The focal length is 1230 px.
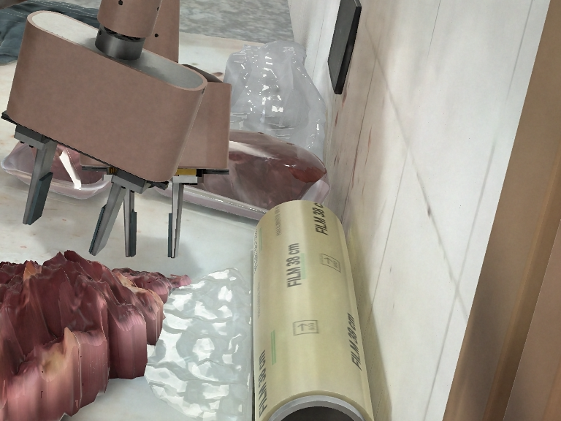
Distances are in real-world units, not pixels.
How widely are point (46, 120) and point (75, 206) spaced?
1.376 ft

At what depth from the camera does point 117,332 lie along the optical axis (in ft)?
3.429

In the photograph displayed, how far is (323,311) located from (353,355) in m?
0.060

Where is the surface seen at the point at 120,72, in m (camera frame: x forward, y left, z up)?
(0.926, 0.120, 0.104)

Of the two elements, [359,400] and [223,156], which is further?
[223,156]

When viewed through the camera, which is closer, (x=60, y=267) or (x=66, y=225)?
(x=60, y=267)

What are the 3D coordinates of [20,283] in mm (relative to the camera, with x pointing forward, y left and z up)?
(1012, 214, -60)

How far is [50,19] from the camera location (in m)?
0.955

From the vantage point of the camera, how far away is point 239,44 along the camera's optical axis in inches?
77.67

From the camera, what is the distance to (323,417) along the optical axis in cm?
108.0

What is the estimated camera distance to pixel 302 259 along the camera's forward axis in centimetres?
118.0

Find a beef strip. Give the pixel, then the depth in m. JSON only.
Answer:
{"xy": [42, 316], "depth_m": 1.001}

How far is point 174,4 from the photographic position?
1186 mm

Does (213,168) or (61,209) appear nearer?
(213,168)

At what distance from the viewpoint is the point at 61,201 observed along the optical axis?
1377 millimetres

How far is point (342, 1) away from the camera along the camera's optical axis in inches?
60.76

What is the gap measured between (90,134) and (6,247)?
34.4 centimetres

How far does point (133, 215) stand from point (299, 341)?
0.807 feet
